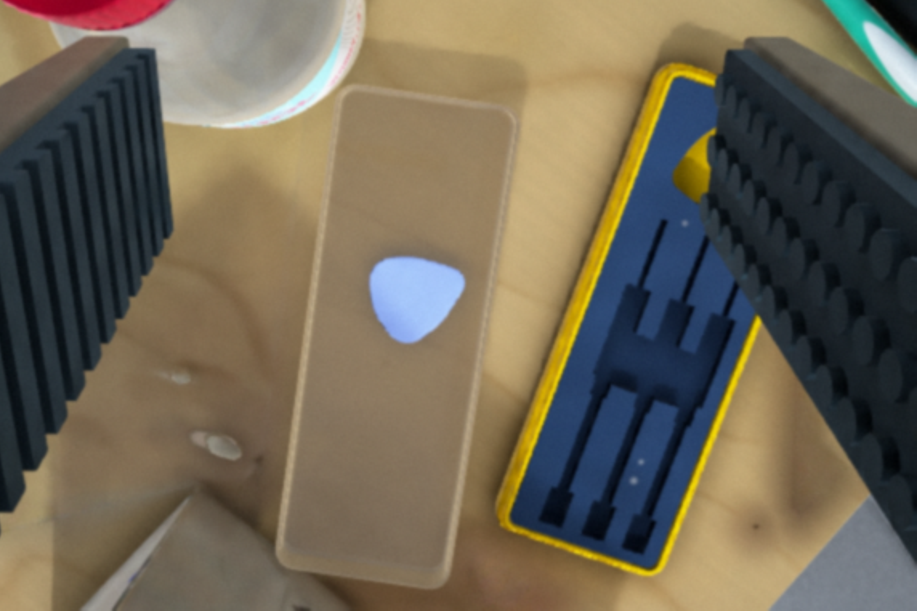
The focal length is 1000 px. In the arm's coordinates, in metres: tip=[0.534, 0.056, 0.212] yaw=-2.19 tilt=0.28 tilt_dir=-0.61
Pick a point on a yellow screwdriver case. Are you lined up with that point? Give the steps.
Yellow screwdriver case: at (529, 432)
Where the gripper would land: (428, 104)
Offset right in the picture ≈ 0.036 m
Offset up in the picture ≈ -0.111 m
Picture right, in the arm's axes = (cos(yaw), sin(yaw)) = (cos(-2.19), sin(-2.19)) = (-0.580, -0.814)
Picture up, in the arm's axes = (-sin(yaw), cos(yaw)) = (0.814, -0.580)
Move = offset right × picture right + offset up × picture up = 0.036 × (-0.580, -0.814) + (-0.111) × (0.814, -0.580) = (-0.111, 0.035) m
Goal = tip + move = (0.534, 0.056) + (-0.111, 0.035) = (0.423, 0.091) m
Distance to move = √((-0.111)² + 0.035²) = 0.116 m
Lined up (within 0.02 m)? 0.116 ≥ 0.02, so no
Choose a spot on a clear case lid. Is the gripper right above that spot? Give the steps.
Clear case lid: at (369, 448)
Where the gripper would land: (428, 104)
Offset right in the picture ≈ -0.020 m
Offset up in the picture ≈ -0.120 m
Picture right, in the arm's axes = (cos(yaw), sin(yaw)) = (cos(-2.19), sin(-2.19)) = (-0.580, -0.814)
Picture up, in the arm's axes = (-sin(yaw), cos(yaw)) = (0.814, -0.580)
Move = offset right × picture right + offset up × picture up = -0.020 × (-0.580, -0.814) + (-0.120) × (0.814, -0.580) = (-0.086, 0.086) m
Goal = tip + move = (0.534, 0.056) + (-0.086, 0.086) = (0.448, 0.142) m
Distance to move = √((-0.086)² + 0.086²) = 0.122 m
Lined up (within 0.02 m)? 0.122 ≥ 0.02, so no
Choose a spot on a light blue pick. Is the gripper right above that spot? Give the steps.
Light blue pick: at (428, 292)
Where the gripper would land: (428, 104)
Offset right in the picture ≈ 0.001 m
Offset up in the picture ≈ -0.064 m
Picture right, in the arm's axes = (cos(yaw), sin(yaw)) = (cos(-2.19), sin(-2.19)) = (-0.580, -0.814)
Picture up, in the arm's axes = (-sin(yaw), cos(yaw)) = (0.814, -0.580)
Move = offset right × picture right + offset up × picture up = 0.001 × (-0.580, -0.814) + (-0.064) × (0.814, -0.580) = (-0.053, 0.036) m
Goal = tip + move = (0.534, 0.056) + (-0.053, 0.036) = (0.481, 0.092) m
Distance to move = √((-0.053)² + 0.036²) = 0.064 m
Lined up (within 0.02 m)? 0.064 ≥ 0.02, so no
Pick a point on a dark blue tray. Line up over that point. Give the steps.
Dark blue tray: at (677, 352)
Where the gripper would land: (428, 104)
Offset right in the picture ≈ 0.085 m
Offset up in the picture ≈ -0.083 m
Picture right, in the arm's axes = (cos(yaw), sin(yaw)) = (cos(-2.19), sin(-2.19)) = (-0.580, -0.814)
Picture up, in the arm's axes = (-sin(yaw), cos(yaw)) = (0.814, -0.580)
Move = offset right × picture right + offset up × picture up = 0.085 × (-0.580, -0.814) + (-0.083) × (0.814, -0.580) = (-0.117, -0.021) m
Goal = tip + move = (0.534, 0.056) + (-0.117, -0.021) = (0.417, 0.035) m
Distance to move = √((-0.117)² + (-0.021)²) = 0.119 m
Lined up before the move (within 0.02 m)? 0.119 ≥ 0.02, so no
